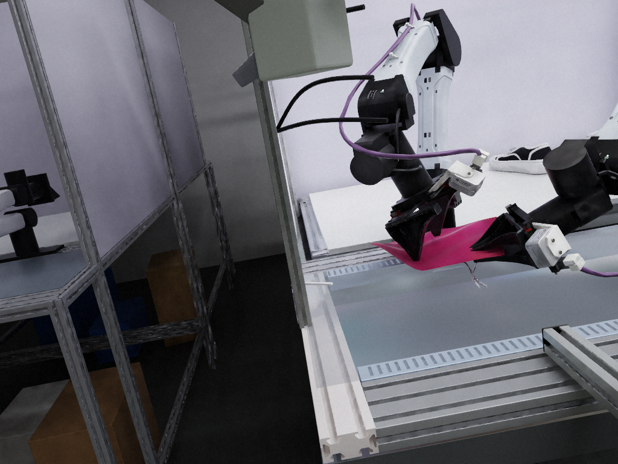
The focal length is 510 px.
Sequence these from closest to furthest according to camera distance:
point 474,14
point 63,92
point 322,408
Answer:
point 322,408 < point 63,92 < point 474,14

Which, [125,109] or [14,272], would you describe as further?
[125,109]

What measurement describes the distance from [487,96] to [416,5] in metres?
0.39

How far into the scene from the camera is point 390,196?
153.7cm

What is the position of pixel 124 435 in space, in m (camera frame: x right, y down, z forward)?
(-0.580, 0.638, 1.588)

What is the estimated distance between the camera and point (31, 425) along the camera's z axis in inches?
73.15

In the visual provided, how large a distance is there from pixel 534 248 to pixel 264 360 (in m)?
2.10

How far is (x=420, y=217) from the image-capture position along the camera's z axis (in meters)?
0.82

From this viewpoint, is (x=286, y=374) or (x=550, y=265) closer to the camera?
(x=550, y=265)

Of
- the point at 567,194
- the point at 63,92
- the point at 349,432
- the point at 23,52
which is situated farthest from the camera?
the point at 63,92

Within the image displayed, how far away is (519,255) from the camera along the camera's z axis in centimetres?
76.8

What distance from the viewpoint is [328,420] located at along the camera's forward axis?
56.0 centimetres

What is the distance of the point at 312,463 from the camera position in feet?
5.96

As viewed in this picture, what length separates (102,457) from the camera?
1229 mm

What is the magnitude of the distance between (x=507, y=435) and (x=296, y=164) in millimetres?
1341

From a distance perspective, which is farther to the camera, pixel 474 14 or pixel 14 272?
pixel 474 14

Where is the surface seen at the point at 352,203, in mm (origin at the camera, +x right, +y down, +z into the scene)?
(132, -87, 1529)

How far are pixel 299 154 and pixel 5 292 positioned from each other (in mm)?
974

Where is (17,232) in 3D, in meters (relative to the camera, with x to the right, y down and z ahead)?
(-0.895, 0.001, 1.552)

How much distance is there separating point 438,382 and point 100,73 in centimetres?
156.6

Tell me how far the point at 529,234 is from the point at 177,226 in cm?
193.5

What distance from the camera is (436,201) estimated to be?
35.55 inches

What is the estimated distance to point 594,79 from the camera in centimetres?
175.5
